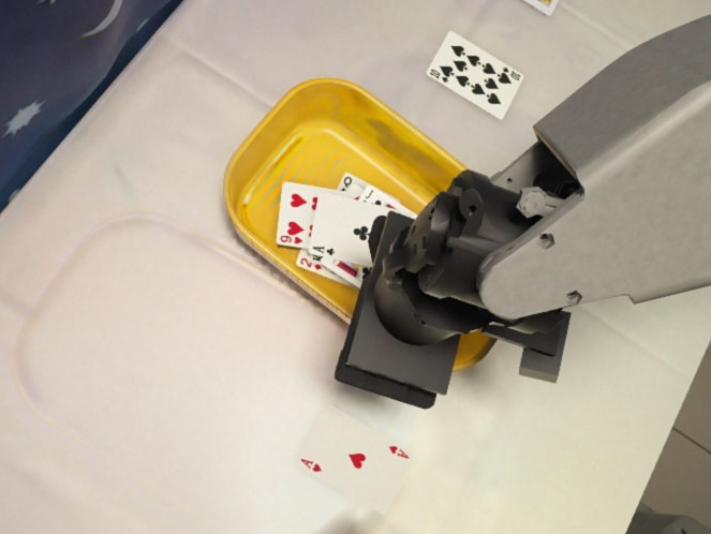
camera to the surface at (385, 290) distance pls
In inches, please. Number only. 17.9
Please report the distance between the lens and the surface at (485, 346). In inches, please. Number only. 24.7
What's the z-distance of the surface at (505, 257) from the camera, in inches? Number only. 12.9
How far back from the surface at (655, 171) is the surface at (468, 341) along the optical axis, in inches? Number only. 13.7
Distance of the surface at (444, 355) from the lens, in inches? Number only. 19.0
